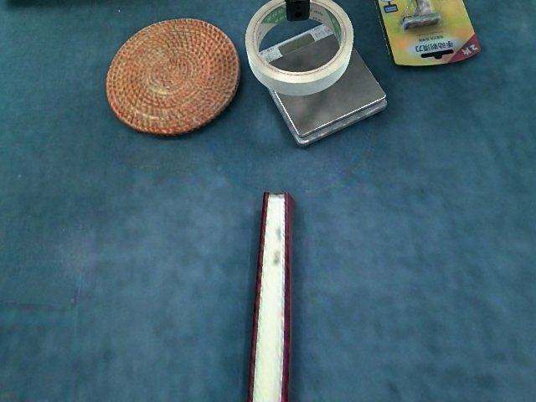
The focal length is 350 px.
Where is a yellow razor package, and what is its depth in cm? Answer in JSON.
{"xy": [413, 18], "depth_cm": 38.9}
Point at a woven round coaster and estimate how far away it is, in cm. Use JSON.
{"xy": [197, 58], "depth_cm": 41.4}
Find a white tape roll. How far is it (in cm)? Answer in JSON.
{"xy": [255, 28], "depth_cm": 32.5}
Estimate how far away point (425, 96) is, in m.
0.383
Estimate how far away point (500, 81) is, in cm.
38.0
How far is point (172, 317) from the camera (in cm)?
33.7
